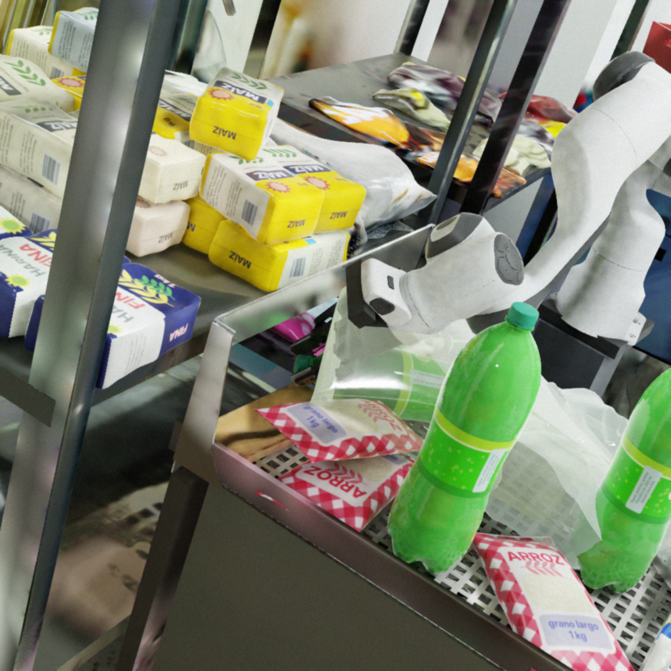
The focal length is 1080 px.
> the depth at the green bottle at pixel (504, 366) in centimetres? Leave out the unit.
114
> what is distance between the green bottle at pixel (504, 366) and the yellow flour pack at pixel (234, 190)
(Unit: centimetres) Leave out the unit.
45
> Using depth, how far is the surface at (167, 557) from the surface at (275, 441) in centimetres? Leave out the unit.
20
